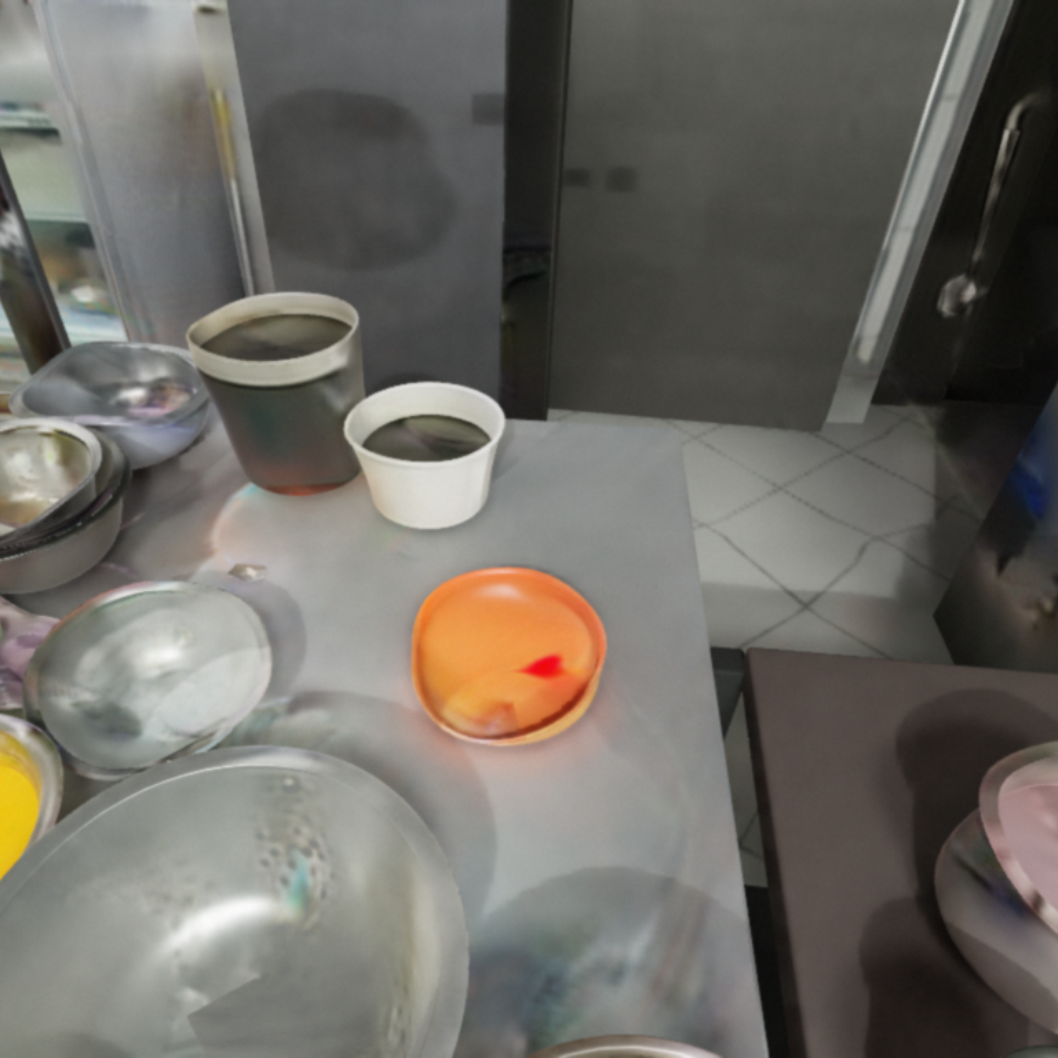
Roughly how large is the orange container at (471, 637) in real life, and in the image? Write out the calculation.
True size: about 14.2 cm
Edges: (412, 656), (605, 656)
Apparent size = 605 - 412 = 193 px
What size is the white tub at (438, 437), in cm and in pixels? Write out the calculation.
True size: about 12.0 cm
Edges: (357, 455), (494, 455)
Apparent size = 494 - 357 = 137 px
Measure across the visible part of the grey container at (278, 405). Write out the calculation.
True size: about 19.6 cm
Edges: (270, 293), (285, 495)
Apparent size = sqrt((285 - 270)^2 + (495 - 293)^2) = 203 px
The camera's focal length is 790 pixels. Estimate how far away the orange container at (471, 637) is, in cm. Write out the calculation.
Depth = focal length * true size / apparent size = 790 * 14.2 / 193 = 58.1 cm
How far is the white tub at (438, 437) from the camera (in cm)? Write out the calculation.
Depth = focal length * true size / apparent size = 790 * 12.0 / 137 = 69.2 cm
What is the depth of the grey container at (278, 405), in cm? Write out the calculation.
Depth = focal length * true size / apparent size = 790 * 19.6 / 203 = 76.3 cm
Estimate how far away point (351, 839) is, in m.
0.42
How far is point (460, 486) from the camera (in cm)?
69.1
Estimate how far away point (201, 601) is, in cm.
57.3
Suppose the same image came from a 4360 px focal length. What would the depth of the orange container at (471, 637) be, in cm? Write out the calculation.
Depth = focal length * true size / apparent size = 4360 * 14.2 / 193 = 320.8 cm
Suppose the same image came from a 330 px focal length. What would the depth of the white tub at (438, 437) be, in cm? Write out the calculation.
Depth = focal length * true size / apparent size = 330 * 12.0 / 137 = 28.9 cm
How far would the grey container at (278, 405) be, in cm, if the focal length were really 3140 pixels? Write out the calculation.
Depth = focal length * true size / apparent size = 3140 * 19.6 / 203 = 303.2 cm
